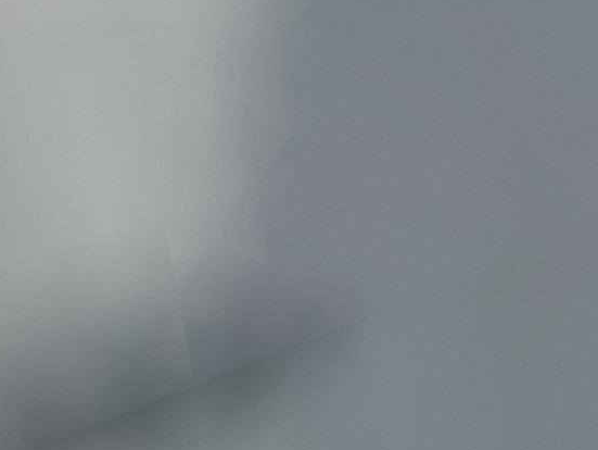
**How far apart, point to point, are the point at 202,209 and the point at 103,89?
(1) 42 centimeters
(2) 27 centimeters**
(2)

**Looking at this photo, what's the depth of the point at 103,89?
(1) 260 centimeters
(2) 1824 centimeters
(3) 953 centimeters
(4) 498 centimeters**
(1)

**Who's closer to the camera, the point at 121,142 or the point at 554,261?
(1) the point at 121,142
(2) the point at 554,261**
(1)

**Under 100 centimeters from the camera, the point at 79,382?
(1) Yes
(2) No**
(2)

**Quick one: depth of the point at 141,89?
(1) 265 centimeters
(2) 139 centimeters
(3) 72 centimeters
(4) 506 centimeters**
(1)

